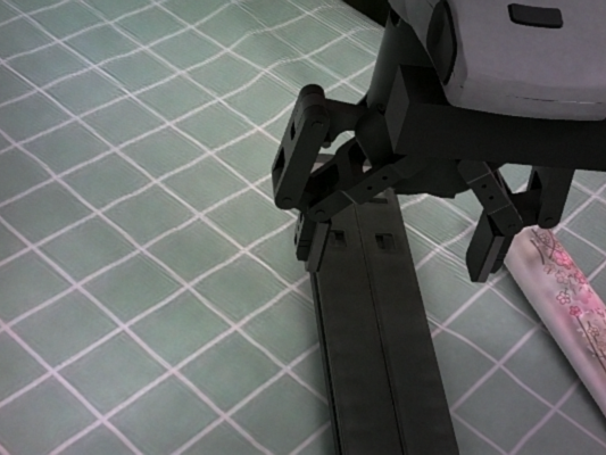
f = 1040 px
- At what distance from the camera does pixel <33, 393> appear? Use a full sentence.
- From where the picture was taken, pixel <33, 393> is about 52 cm away.
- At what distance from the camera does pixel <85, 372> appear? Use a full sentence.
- From where the picture was taken, pixel <85, 372> is about 54 cm away.
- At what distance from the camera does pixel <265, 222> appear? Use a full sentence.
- From where the picture was taken, pixel <265, 222> is about 64 cm away.
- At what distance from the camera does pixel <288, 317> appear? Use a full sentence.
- From where the picture was taken, pixel <288, 317> is about 59 cm away.
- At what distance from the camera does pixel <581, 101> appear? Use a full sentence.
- From where the picture was taken, pixel <581, 101> is about 38 cm away.
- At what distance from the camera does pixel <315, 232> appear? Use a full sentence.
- From where the picture was taken, pixel <315, 232> is about 53 cm away.
